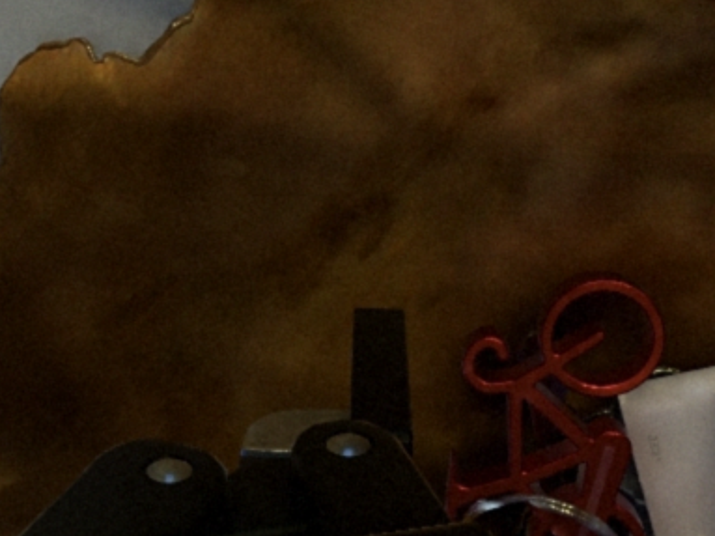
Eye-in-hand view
Operator: What's the distance from my viewpoint to the red bicycle keychain at (585, 456)?
Robot: about 193 mm
Operator: Between the spot at (23, 490) and the spot at (656, 15), which is at greater depth?
Robot: the spot at (23, 490)
Operator: what is distance between the spot at (43, 148) and the red bicycle keychain at (585, 456)
Robot: about 100 mm
Operator: Let me check the distance from the spot at (400, 189) to the spot at (295, 193).
Robot: about 18 mm
Operator: Seen from the camera, which is farther off, the spot at (43, 148) or the spot at (295, 193)?
Robot: the spot at (295, 193)
Operator: Give me the range from the camera to the spot at (478, 434).
Robot: about 207 mm
